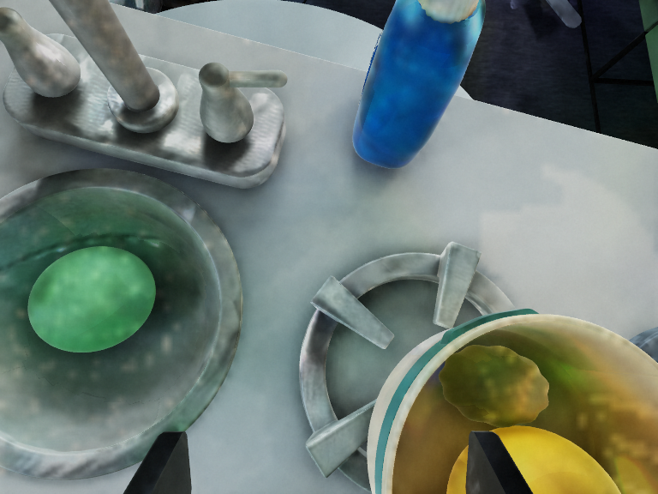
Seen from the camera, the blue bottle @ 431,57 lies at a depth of 163 mm.
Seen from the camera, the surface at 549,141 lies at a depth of 266 mm.
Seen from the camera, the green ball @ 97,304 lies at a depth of 225 mm.
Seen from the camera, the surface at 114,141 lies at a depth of 225 mm.
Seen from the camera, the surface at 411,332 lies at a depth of 233 mm.
